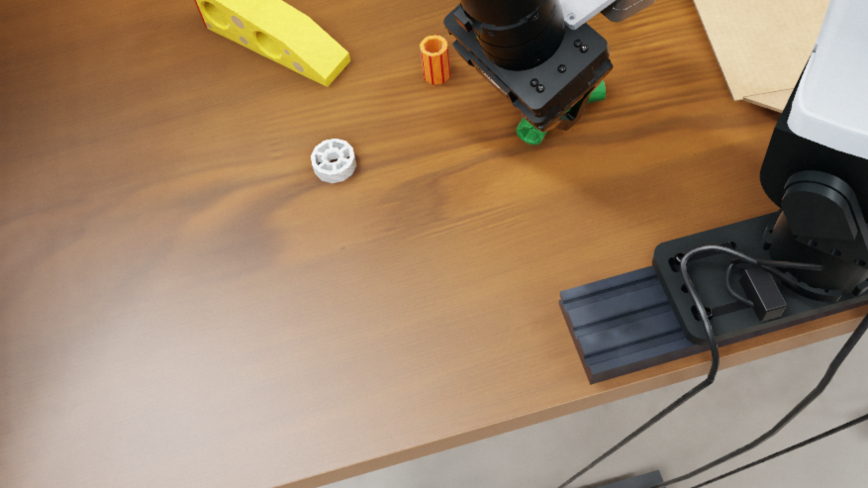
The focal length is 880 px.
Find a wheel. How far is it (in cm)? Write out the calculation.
Pixel: (325, 148)
Edges: (311, 165), (355, 156)
Span in the image = sqrt((355 - 311)**2 + (165 - 156)**2) = 45 px
True span ~ 3.3 cm
Distance from the camera = focal length * true span / span in the image = 880 * 3.3 / 45 = 64.5 cm
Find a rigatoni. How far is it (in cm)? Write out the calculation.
Pixel: (439, 70)
Edges: (432, 35), (438, 83)
Span in the image = sqrt((438 - 432)**2 + (83 - 35)**2) = 48 px
True span ~ 3.9 cm
Distance from the camera = focal length * true span / span in the image = 880 * 3.9 / 48 = 71.5 cm
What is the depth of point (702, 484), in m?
1.070
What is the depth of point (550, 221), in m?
0.625
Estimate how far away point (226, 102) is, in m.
0.708
